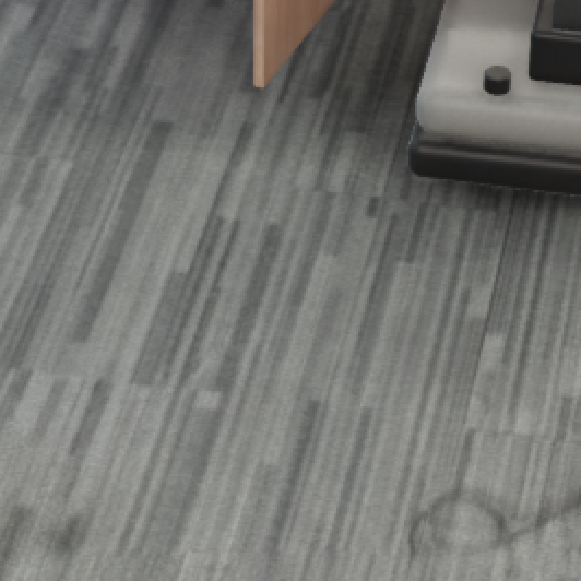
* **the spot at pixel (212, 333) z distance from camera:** 4.03 m
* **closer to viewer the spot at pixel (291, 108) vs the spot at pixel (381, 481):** the spot at pixel (381, 481)
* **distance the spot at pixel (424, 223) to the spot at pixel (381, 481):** 0.57 m
